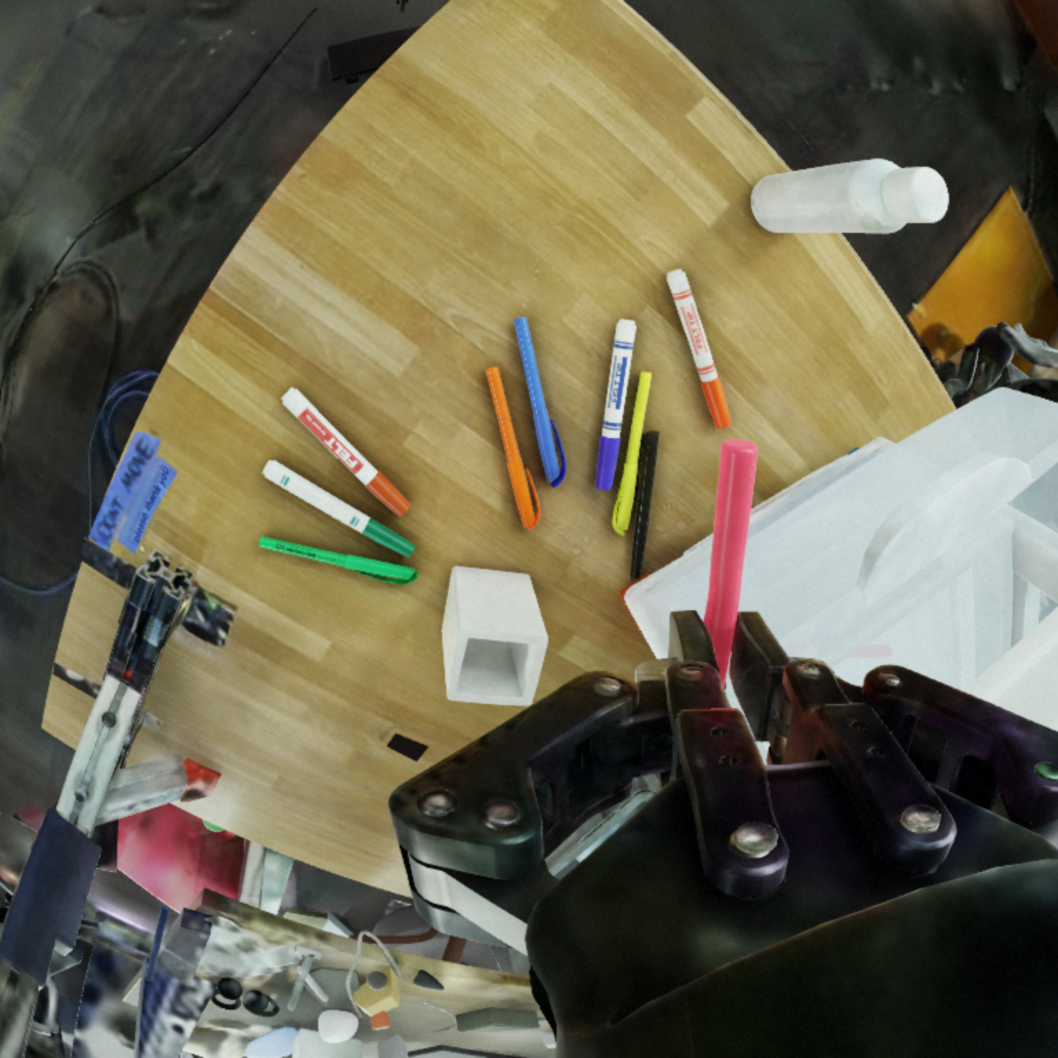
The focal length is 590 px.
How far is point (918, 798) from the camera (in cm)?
7.4
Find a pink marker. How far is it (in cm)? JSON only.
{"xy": [729, 509], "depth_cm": 14.2}
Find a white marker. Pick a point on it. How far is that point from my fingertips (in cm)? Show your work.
Where the fingertips would meet: pixel (711, 642), depth ≈ 17.0 cm
White marker: pixel (619, 375), depth ≈ 43.8 cm
Forward = object depth - fingertip depth = 43.8 - 17.0 = 26.8 cm
Right of the fingertips ≈ -2.0 cm
Down from the fingertips ≈ -15.0 cm
Distance = sqrt(forward^2 + right^2 + down^2) = sqrt(26.8^2 + (-2.0)^2 + (-15.0)^2) = 30.8 cm
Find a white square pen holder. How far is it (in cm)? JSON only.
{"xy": [477, 664], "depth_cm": 46.2}
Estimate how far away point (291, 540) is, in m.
0.43
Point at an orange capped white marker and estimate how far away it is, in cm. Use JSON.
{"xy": [692, 325], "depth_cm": 43.6}
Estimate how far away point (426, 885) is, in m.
0.08
